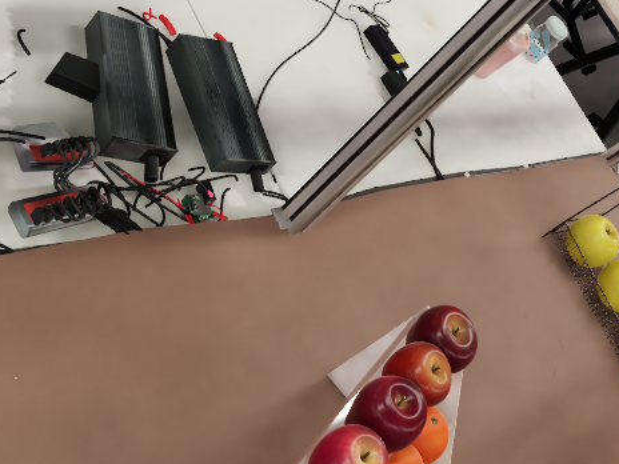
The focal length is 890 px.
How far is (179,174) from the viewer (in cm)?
136.2

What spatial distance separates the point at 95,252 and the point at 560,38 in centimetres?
149.7

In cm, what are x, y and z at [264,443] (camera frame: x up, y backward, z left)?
(-27.3, -120.2, 5.4)

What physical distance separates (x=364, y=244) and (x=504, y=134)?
0.672 metres

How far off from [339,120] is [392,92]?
0.194m

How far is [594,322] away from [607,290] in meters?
0.075

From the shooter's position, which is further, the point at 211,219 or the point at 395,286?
the point at 395,286

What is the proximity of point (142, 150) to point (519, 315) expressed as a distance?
31.26 inches

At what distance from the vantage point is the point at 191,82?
1428 millimetres

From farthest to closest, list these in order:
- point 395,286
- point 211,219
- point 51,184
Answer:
point 395,286, point 211,219, point 51,184

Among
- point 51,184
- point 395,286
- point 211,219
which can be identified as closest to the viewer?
point 51,184

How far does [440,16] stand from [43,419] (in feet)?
4.745

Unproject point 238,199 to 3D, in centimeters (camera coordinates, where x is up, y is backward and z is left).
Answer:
(5.2, -140.8, 10.8)

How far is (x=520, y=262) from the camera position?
1.781 m

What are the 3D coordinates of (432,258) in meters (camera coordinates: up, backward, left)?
(-0.047, -1.613, -0.225)

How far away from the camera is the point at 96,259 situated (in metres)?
1.191

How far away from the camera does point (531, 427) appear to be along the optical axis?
60.60 inches

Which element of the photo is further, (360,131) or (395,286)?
(395,286)

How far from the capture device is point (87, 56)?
4.495 ft

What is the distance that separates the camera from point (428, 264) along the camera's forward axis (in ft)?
5.237

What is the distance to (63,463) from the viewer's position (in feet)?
3.399

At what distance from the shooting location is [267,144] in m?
1.452
